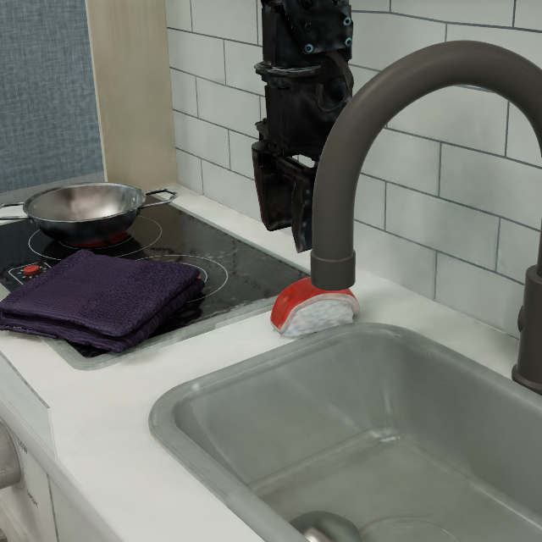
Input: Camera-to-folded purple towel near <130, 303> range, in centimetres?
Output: About 55.3 cm.
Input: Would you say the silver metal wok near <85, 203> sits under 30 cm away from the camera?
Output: No.
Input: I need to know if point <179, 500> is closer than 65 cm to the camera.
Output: Yes.
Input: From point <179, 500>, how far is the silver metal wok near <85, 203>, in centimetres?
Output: About 39.7 cm.
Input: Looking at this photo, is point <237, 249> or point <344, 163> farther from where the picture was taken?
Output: Point <237, 249>.
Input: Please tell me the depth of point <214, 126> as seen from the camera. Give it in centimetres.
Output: About 77.2 cm.
